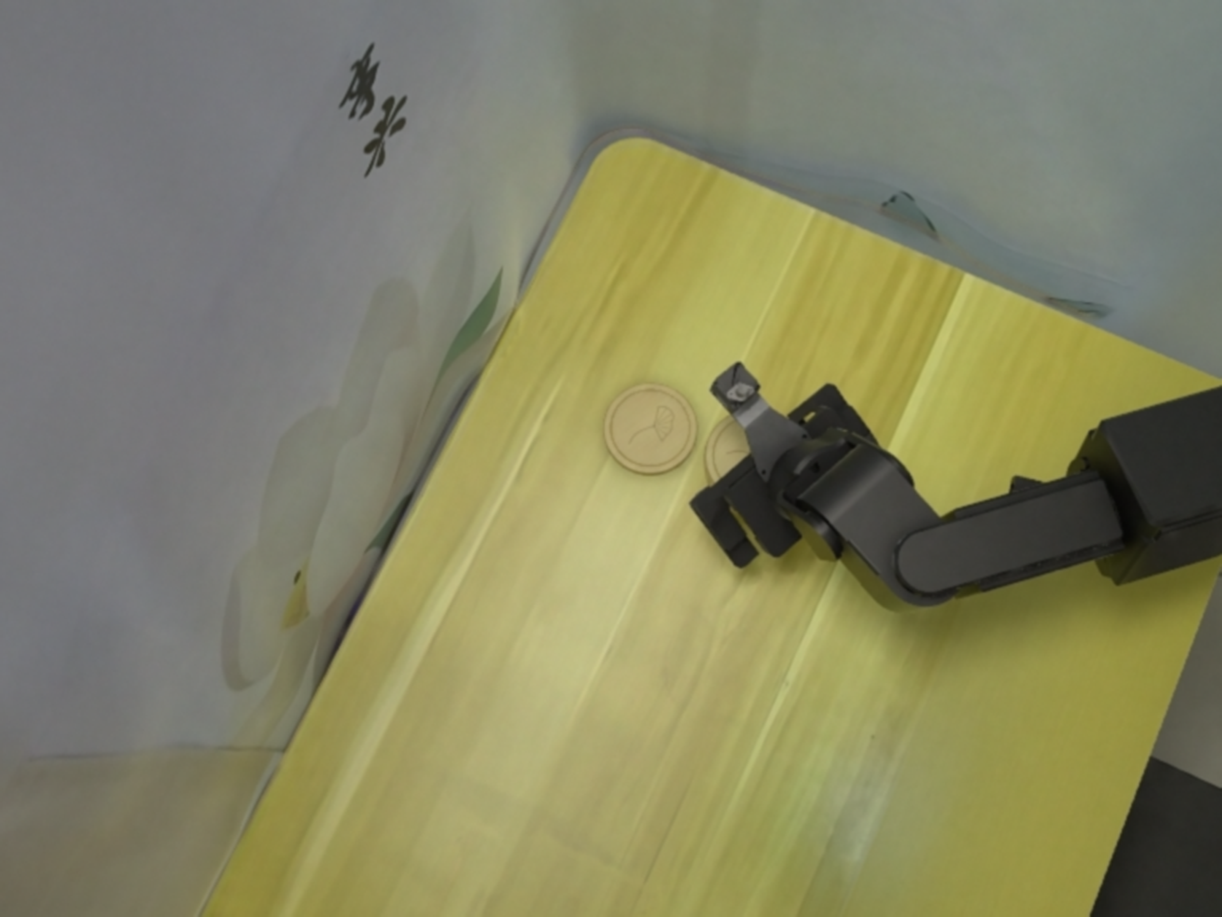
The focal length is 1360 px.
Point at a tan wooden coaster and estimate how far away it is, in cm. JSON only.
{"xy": [638, 444], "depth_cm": 110.5}
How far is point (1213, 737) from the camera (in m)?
1.759
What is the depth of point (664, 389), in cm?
111.5
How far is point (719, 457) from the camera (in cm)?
106.1
